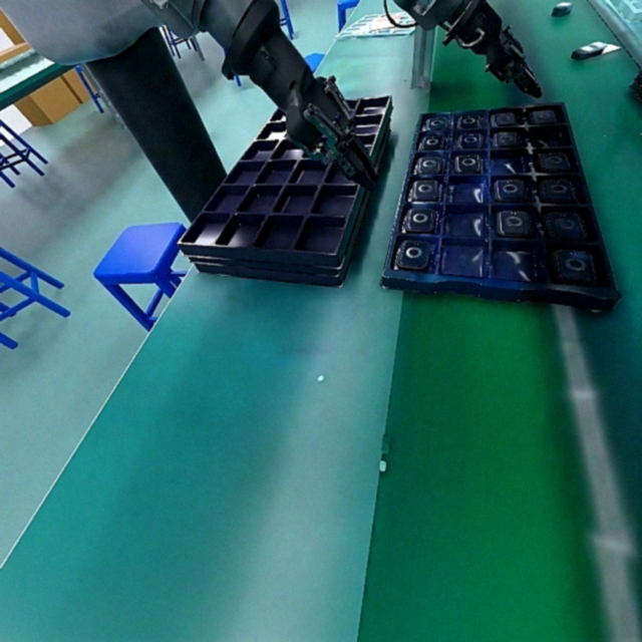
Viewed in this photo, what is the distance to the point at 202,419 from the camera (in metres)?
0.338

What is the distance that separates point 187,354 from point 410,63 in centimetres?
96.5

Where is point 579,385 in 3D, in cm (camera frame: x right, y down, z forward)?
(25.5, 6.4, 28.5)

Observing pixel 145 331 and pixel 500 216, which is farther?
pixel 145 331

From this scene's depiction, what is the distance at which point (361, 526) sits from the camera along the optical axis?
0.254 meters

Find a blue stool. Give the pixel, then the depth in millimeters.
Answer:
[140,250], 1070 millimeters

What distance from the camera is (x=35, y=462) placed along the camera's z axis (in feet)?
3.871

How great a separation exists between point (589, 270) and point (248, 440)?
0.428 metres

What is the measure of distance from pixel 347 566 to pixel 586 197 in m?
0.522

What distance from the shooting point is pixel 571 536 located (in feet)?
0.748

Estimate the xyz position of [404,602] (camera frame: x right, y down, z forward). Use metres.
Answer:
(0.065, 0.219, 0.225)

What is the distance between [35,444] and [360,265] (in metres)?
1.617

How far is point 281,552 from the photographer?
25.5cm

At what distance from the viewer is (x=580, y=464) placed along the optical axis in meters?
0.251

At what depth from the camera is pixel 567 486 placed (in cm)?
24.5

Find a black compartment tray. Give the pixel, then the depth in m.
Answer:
(515, 279), 0.354 m

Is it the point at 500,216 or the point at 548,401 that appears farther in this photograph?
the point at 500,216

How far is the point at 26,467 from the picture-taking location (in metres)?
1.175

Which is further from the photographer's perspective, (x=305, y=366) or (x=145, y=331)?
(x=145, y=331)
